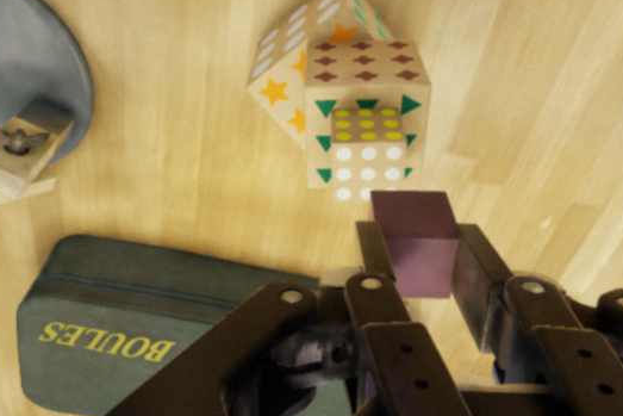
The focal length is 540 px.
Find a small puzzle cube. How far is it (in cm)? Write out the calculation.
Location: (359, 137)
Endpoints: (331, 155), (406, 154)
Span in the image = √((406 - 331)² + (155 - 154)²) = 75 px
Real span ≈ 2.9 cm
Distance from the camera = focal length × real span / span in the image = 540 × 2.9 / 75 = 20.9 cm
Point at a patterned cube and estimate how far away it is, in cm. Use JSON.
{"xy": [335, 6], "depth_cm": 27.3}
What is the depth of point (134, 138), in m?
0.39
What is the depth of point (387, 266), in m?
0.14
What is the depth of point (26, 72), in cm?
35.5
